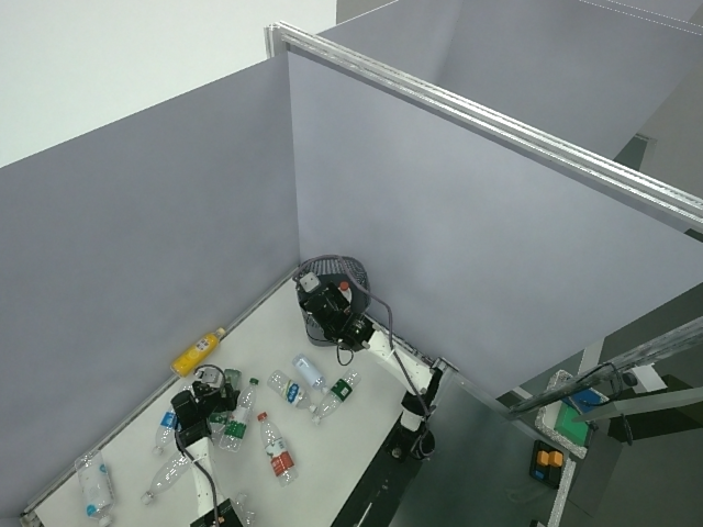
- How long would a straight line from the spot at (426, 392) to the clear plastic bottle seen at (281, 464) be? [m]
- 0.558 m
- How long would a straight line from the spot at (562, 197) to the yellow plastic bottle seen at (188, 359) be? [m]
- 1.221 m
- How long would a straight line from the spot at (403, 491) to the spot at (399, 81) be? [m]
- 1.168 m
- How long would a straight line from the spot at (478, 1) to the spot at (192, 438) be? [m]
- 2.071 m
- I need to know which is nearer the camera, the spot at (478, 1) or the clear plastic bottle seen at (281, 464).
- the clear plastic bottle seen at (281, 464)
